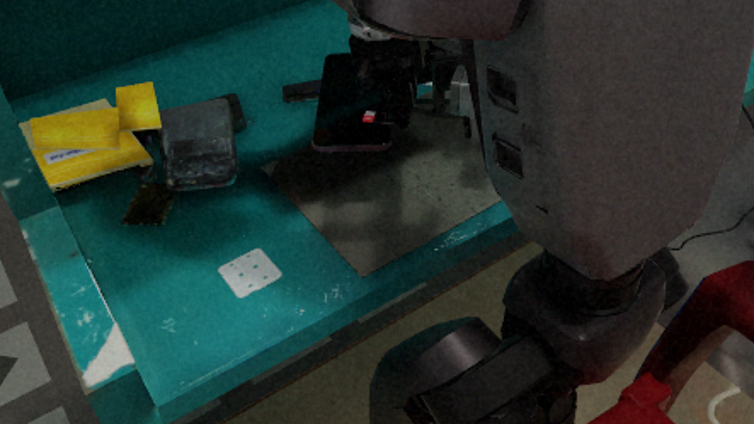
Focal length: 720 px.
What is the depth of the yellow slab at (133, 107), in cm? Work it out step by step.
Physical size ~ 4.3 cm
Edges: (119, 109), (156, 105)
Size in pixels = sqrt((156 - 119)**2 + (109 - 105)**2) = 37 px
Distance from the camera = focal length * physical size / size in pixels = 720 * 4.3 / 37 = 83.7 cm
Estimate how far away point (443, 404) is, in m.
0.656
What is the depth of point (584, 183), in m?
0.479
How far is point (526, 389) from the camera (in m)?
0.646
